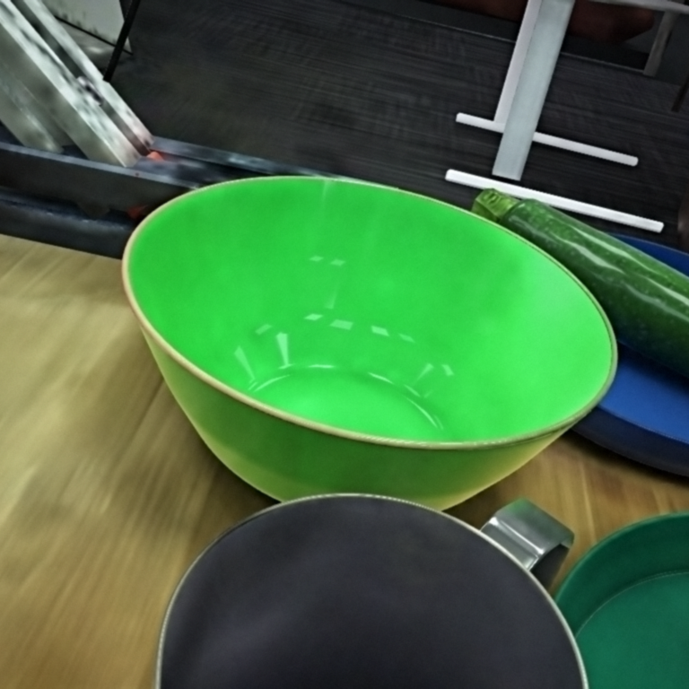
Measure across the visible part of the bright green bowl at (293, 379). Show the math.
Actual size: about 14.7 cm
Opposite edges: (141, 330), (617, 357)
Apparent size = sqrt((617 - 141)^2 + (357 - 330)^2) = 477 px
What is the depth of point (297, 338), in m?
0.330
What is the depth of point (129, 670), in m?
0.212
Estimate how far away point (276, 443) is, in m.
0.214
